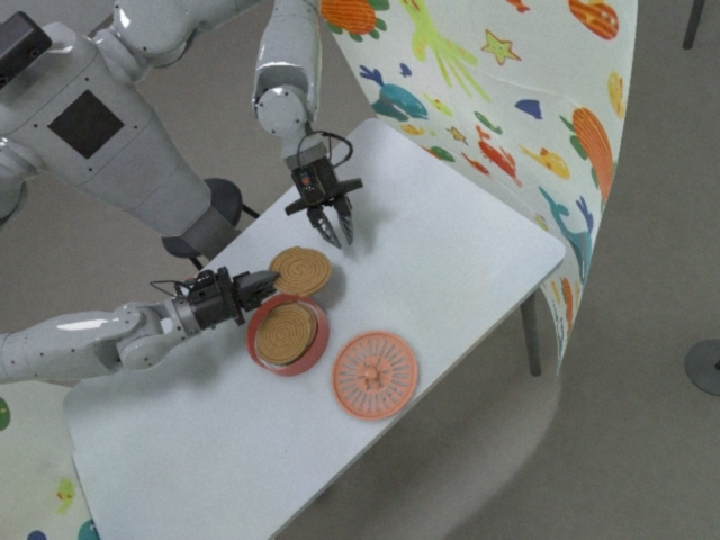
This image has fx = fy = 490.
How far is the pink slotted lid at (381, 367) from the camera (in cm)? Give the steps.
Real size ≈ 16.1 cm
Endpoints: (342, 407), (406, 343)
Size in the image = √((406 − 342)² + (407 − 343)²) = 91 px
Depth = focal length × real size ÷ size in the image = 490 × 16.1 ÷ 91 = 86.7 cm
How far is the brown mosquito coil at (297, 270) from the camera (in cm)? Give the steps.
Real size ≈ 11.8 cm
Endpoints: (270, 264), (329, 278)
Size in the image = √((329 − 270)² + (278 − 264)²) = 61 px
Depth = focal length × real size ÷ size in the image = 490 × 11.8 ÷ 61 = 94.8 cm
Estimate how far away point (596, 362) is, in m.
1.46
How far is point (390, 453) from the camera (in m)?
1.54
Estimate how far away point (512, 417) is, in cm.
146.7
